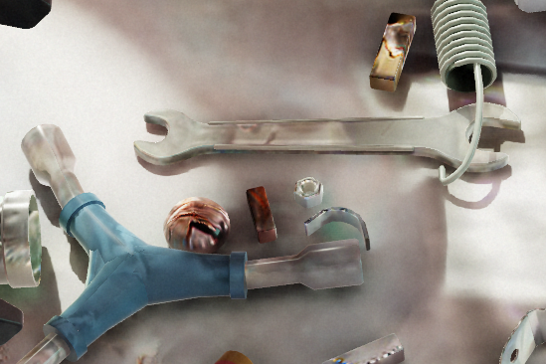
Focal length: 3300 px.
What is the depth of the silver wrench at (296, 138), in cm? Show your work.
Actual size ≈ 11.3 cm
Edges: (134, 141), (470, 136)
Apparent size = √((470 - 134)² + (141 - 136)²) = 336 px
Distance = focal length × actual size / apparent size = 3300 × 11.3 / 336 = 111.0 cm
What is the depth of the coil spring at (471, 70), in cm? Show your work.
Actual size ≈ 1.9 cm
Edges: (439, 72), (496, 69)
Apparent size = √((496 - 439)² + (72 - 69)²) = 57 px
Distance = focal length × actual size / apparent size = 3300 × 1.9 / 57 = 110.0 cm
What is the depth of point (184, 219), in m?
1.086
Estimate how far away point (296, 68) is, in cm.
113.7
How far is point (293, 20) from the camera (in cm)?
115.1
